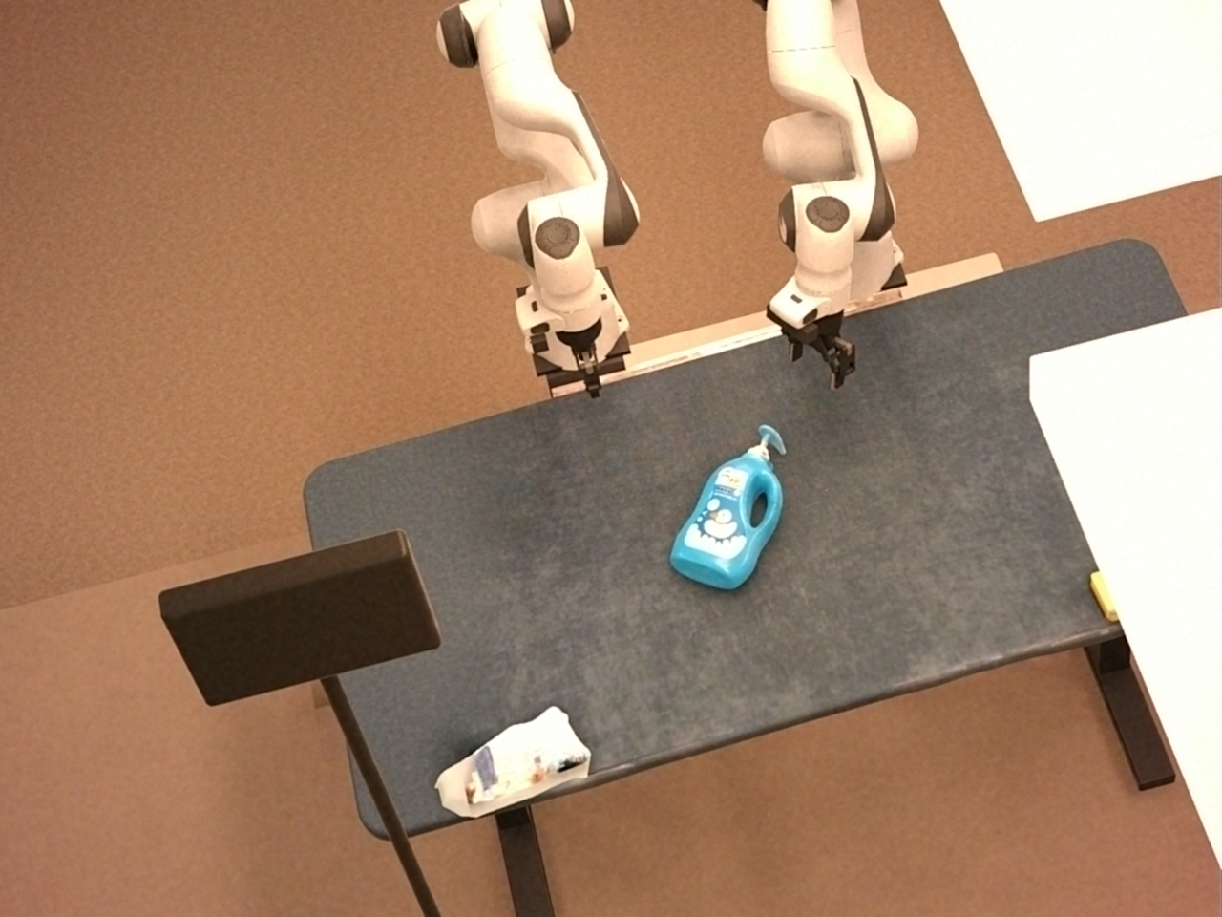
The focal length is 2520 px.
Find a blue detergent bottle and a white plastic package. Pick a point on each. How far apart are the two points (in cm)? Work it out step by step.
Blue detergent bottle: at (728, 557), depth ~ 404.9 cm
White plastic package: at (510, 776), depth ~ 391.0 cm
Gap in the image plane ~ 48.1 cm
Depth gap = 404.9 - 391.0 = 13.9 cm
Total distance = sqrt(gap in the image plane**2 + depth gap**2) = sqrt(48.1**2 + 13.9**2) = 50.1 cm
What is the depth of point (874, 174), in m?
3.946
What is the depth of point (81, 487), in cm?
535.5
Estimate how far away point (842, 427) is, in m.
4.255
